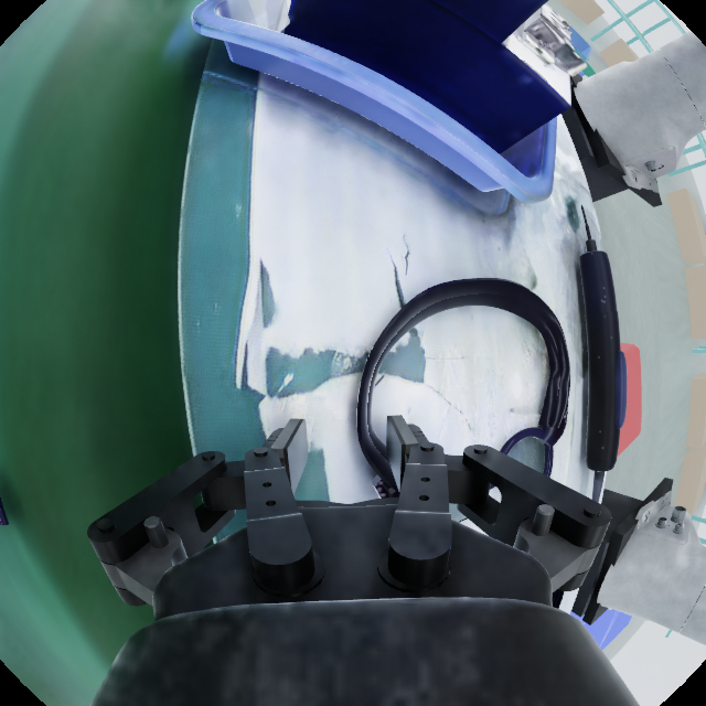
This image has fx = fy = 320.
(1) What is the depth value of the blue tray at (243, 34)? [millimeters] Leave out the unit.
Solution: 98
(2) At what distance from the camera does the point at (346, 444) appear? [millimeters] Leave out the unit.
Solution: 163
(3) What's the depth to the point at (480, 256)? [millimeters] Leave out the unit.
Solution: 190
